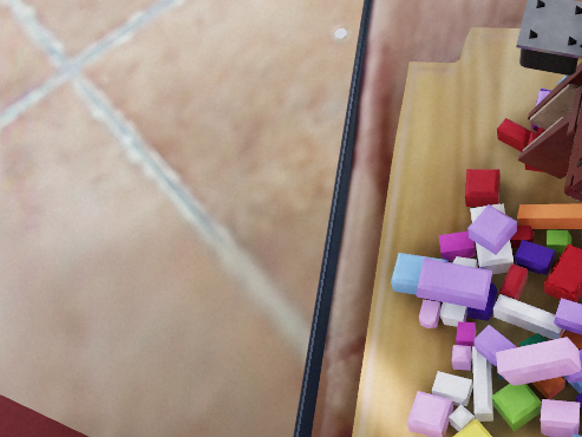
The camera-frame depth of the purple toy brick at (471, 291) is 58 centimeters.
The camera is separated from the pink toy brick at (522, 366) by 54 centimeters.
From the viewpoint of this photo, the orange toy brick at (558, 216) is 59 centimeters away.
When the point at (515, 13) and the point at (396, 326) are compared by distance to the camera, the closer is the point at (396, 326).
